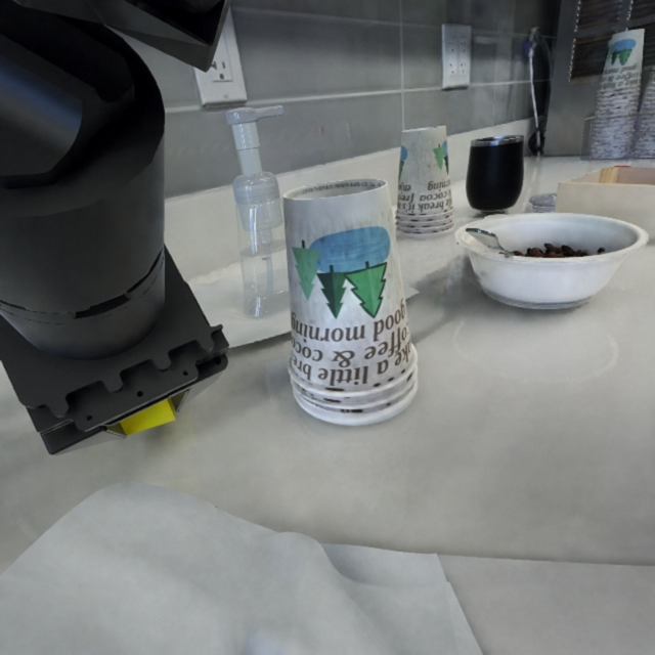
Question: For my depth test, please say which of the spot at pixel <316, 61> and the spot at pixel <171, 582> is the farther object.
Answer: The spot at pixel <316, 61>

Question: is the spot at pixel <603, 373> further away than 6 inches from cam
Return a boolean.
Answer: True

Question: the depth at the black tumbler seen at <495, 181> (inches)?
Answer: 24.7 inches

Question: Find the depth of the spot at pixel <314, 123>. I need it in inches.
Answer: 25.7 inches

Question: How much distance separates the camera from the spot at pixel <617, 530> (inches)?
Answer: 6.8 inches

